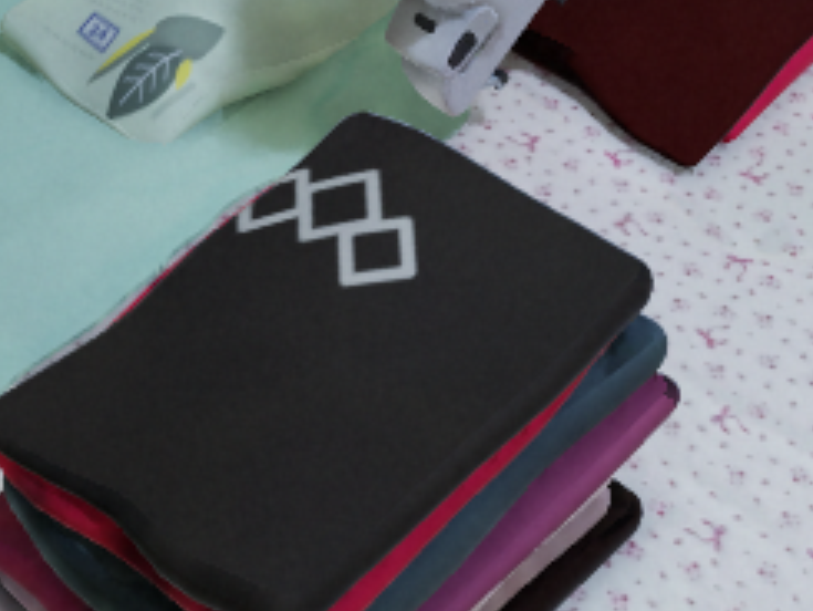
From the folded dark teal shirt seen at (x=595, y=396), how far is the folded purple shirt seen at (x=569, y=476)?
5.0 cm
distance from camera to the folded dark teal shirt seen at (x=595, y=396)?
93.3 cm
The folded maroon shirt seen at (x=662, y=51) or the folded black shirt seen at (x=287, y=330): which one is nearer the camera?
the folded black shirt
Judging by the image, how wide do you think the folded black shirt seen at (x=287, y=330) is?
31.1 cm
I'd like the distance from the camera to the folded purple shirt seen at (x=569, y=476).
93.5 cm
